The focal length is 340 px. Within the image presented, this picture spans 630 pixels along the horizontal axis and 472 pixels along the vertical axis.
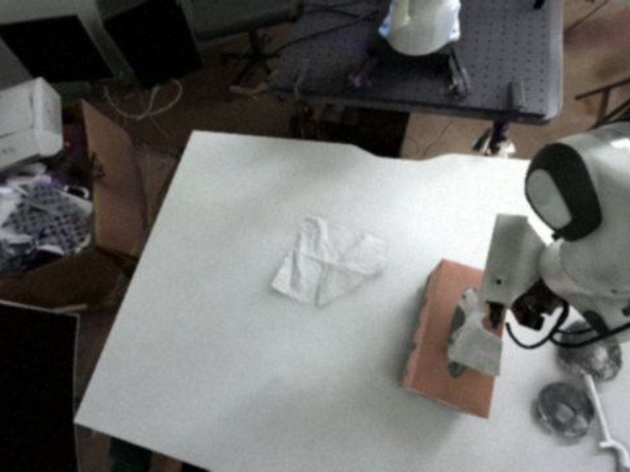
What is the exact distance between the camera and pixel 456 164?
868 millimetres

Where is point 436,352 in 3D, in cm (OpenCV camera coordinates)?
(19.7, 19.2, 58.5)

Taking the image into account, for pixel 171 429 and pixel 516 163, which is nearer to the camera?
pixel 171 429

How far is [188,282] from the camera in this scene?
2.588 feet

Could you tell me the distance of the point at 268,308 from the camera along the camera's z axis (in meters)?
0.753

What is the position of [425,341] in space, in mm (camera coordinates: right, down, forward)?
(183, 178, 594)

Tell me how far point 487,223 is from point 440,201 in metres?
0.110

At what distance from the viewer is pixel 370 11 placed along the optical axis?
0.977 metres

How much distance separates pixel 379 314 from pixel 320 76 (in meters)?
0.617

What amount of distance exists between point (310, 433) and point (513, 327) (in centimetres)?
45.0

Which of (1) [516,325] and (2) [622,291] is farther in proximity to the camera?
(1) [516,325]

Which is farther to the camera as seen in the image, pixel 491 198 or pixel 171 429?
pixel 491 198

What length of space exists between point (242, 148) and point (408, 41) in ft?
1.596

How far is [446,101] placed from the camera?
2.740ft

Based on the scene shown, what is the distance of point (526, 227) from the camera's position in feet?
1.616

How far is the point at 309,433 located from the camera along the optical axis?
654 millimetres

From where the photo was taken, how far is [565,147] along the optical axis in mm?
387
